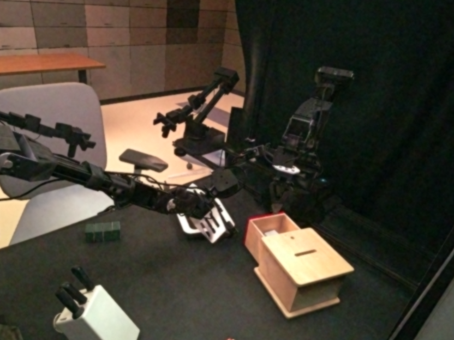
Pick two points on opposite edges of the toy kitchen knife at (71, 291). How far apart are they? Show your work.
Real size ≈ 5.6 cm
Opposite edges: (61, 282), (85, 303)
Apparent size = √((85 - 61)² + (303 - 282)²) = 32 px
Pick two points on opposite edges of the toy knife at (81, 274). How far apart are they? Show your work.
Real size ≈ 5.7 cm
Opposite edges: (76, 264), (90, 292)
Apparent size = √((90 - 76)² + (292 - 264)²) = 31 px
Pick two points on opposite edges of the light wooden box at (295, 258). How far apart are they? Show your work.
Real size ≈ 18.1 cm
Opposite edges: (261, 282), (324, 240)
Apparent size = √((324 - 261)² + (282 - 240)²) = 76 px
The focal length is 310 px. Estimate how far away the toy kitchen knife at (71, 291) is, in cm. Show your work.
Depth = focal length × real size / apparent size = 310 × 5.6 / 32 = 54.2 cm
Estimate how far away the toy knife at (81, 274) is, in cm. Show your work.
Depth = focal length × real size / apparent size = 310 × 5.7 / 31 = 57.0 cm
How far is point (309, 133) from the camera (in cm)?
73.3
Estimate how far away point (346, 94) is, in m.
1.060
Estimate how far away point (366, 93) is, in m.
1.021
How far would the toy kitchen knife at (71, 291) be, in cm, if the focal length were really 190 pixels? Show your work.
Depth = focal length × real size / apparent size = 190 × 5.6 / 32 = 33.2 cm
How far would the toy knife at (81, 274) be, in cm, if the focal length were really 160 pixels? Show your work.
Depth = focal length × real size / apparent size = 160 × 5.7 / 31 = 29.4 cm
